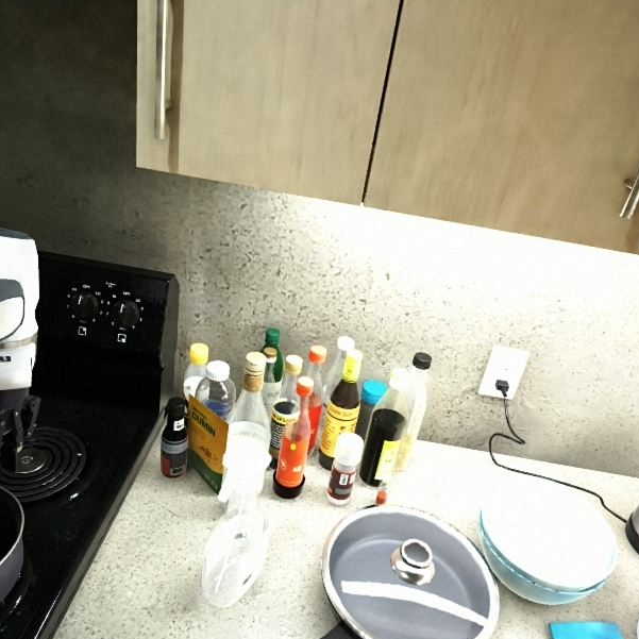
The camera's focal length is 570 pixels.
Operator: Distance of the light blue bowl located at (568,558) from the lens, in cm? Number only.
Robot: 99.4
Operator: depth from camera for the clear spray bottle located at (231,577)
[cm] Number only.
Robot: 80.5
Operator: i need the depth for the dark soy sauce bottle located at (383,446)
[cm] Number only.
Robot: 106.2
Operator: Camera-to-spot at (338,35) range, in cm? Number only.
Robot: 65.1
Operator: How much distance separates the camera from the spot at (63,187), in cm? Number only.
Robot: 106.7
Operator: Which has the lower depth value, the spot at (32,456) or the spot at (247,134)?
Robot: spot at (247,134)
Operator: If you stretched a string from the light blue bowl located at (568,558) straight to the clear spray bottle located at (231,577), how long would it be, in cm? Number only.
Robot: 59.5
